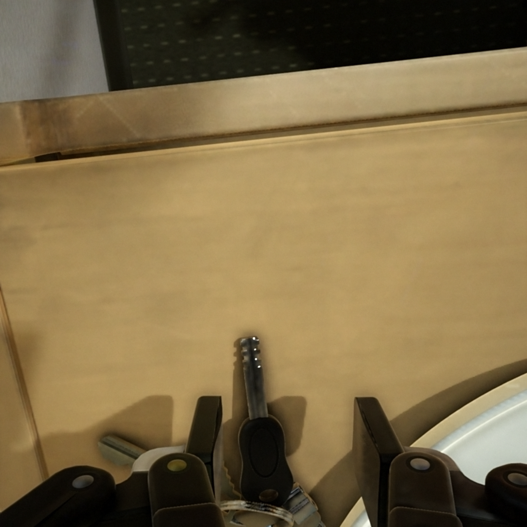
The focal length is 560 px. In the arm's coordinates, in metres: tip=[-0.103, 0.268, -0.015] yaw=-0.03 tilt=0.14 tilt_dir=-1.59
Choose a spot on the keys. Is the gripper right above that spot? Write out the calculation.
Keys: pixel (273, 464)
Going straight down, the gripper lands at: (285, 383)
Offset right in the image ≈ -0.003 m
Offset up in the image ≈ -0.022 m
Image right, in the arm's axes = (cos(yaw), sin(yaw)) = (cos(-0.03), sin(-0.03)) = (1.000, -0.030)
Image up, in the arm's axes = (-sin(yaw), cos(yaw)) = (0.030, 1.000)
Move = offset right * image right + offset up * image up = -0.003 * (1.000, -0.030) + (-0.022) * (0.030, 1.000) = (-0.004, -0.022) m
New position = tip + move = (-0.103, 0.268) + (-0.004, -0.022) = (-0.107, 0.246) m
Length of the move = sqrt((-0.004)^2 + (-0.022)^2) = 0.022 m
Lined up (within 0.02 m)? 0.022 >= 0.02, so no
